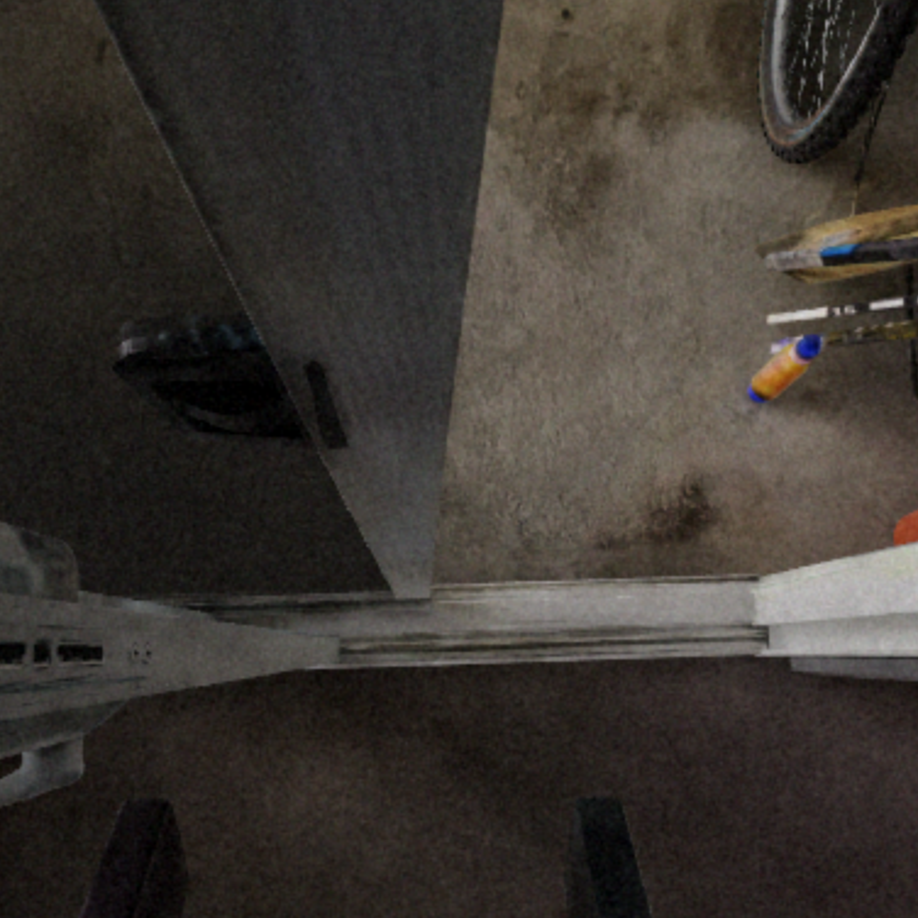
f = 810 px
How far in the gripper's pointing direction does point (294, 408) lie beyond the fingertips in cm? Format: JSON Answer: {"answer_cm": 15.4}
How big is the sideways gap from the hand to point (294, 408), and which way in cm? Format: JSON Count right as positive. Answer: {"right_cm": -3.3}
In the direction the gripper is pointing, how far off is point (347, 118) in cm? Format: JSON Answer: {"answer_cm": 4.1}
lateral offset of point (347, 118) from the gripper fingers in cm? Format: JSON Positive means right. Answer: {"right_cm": -0.3}
